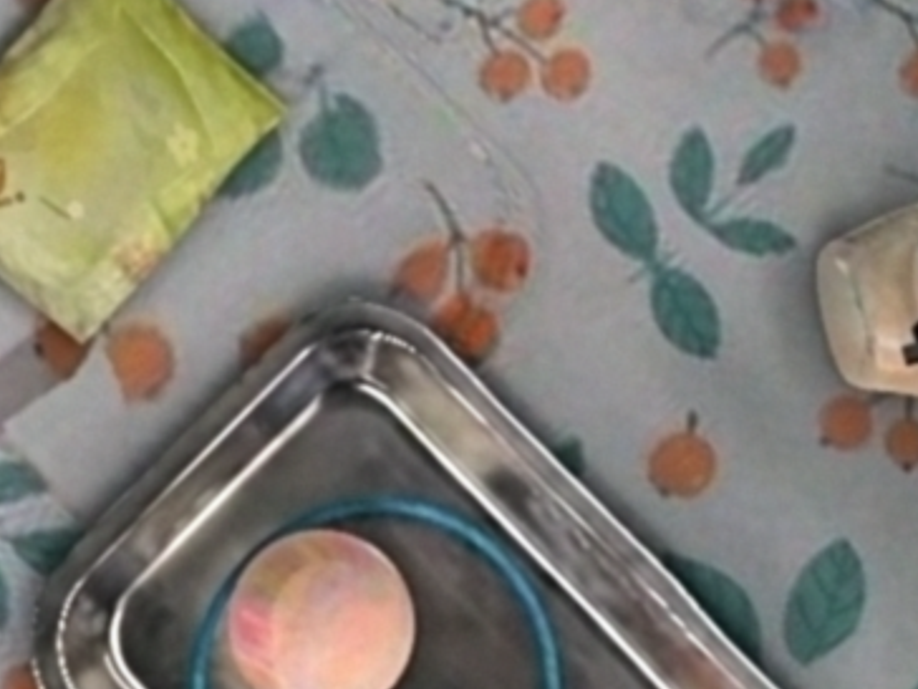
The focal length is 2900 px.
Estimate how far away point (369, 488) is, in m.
1.04
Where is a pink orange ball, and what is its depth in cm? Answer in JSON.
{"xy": [341, 627], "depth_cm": 96.3}
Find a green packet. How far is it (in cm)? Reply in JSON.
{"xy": [79, 145], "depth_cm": 102.9}
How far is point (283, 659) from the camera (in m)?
0.97
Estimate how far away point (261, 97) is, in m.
1.05
